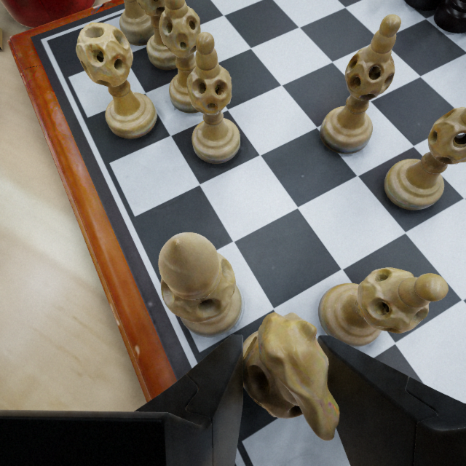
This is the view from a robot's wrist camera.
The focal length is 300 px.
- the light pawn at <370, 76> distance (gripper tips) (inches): 5
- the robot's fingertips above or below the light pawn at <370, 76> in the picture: below
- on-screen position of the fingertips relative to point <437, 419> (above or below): above
